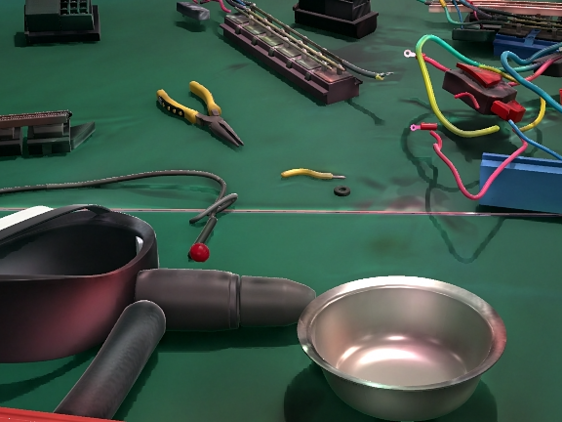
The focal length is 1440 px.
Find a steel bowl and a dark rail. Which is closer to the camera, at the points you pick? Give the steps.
Steel bowl: at (382, 334), depth ≈ 117.5 cm
Dark rail: at (301, 64), depth ≈ 163.3 cm
Compare the depths: 117.5 < 163.3
Closer to the camera: steel bowl
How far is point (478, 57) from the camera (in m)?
1.69
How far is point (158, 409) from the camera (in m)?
1.13
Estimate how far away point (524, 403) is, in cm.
110.9
